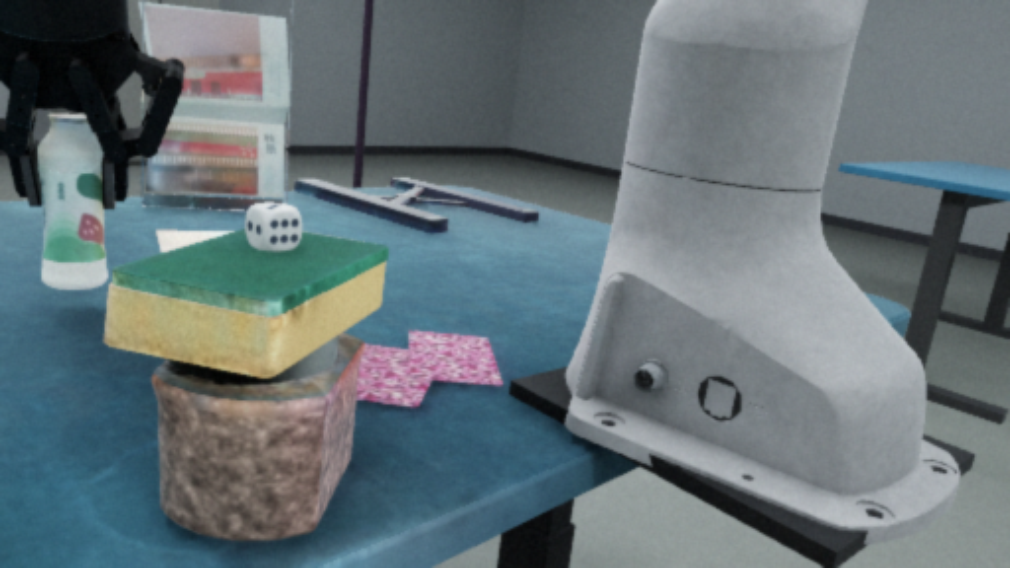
Query: Find the true width of the white die located at (x=287, y=219). (Unit: inches)
Result: 0.9in.
Query: How far into the scene is the reddish-brown mottled container located at (x=298, y=448), counting from the camera, in inches?
Result: 11.9in.
Query: Next: the white die located at (x=287, y=219) or the green sponge located at (x=243, y=284), which is closer to the camera?
Result: The green sponge.
Query: How far back from the lens is the folding laptop stand located at (x=423, y=219), in inches?
Result: 34.9in.
